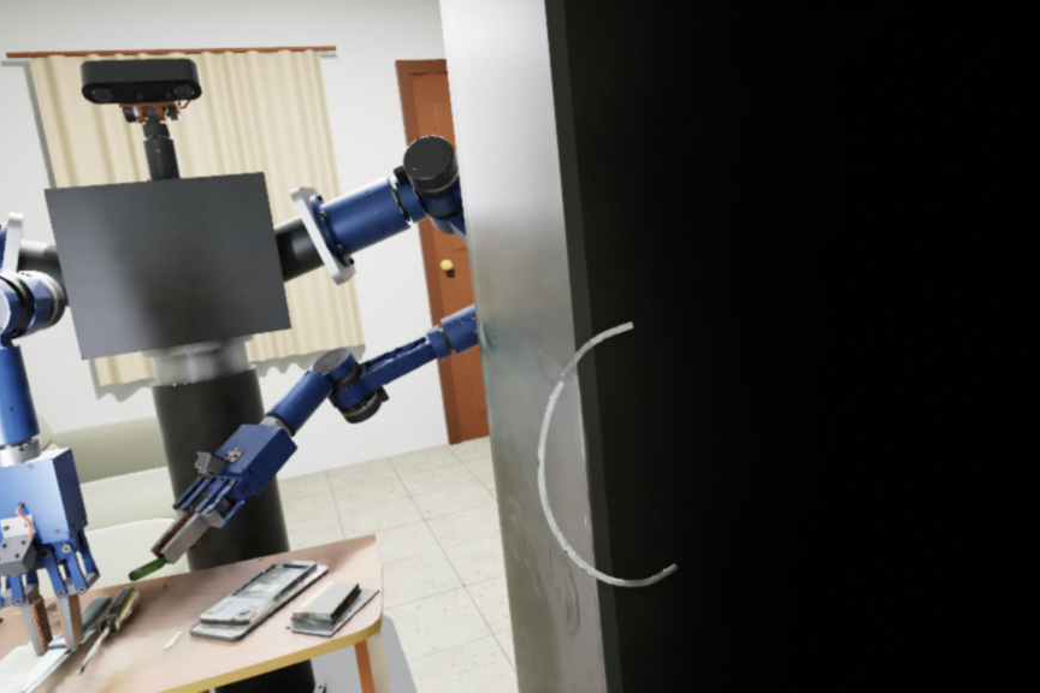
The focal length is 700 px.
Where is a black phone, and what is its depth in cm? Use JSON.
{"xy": [237, 609], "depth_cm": 74.9}
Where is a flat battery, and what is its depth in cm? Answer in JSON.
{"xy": [311, 628], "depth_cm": 71.5}
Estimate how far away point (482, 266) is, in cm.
86.7
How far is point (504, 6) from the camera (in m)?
0.639
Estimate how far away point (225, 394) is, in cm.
109.4
